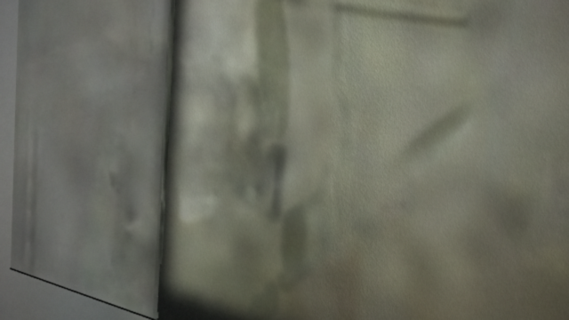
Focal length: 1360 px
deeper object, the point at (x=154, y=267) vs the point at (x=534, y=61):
the point at (x=154, y=267)
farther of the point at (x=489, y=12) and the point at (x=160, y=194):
the point at (x=160, y=194)
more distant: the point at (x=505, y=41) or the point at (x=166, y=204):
the point at (x=166, y=204)
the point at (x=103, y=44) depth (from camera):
4.3 m
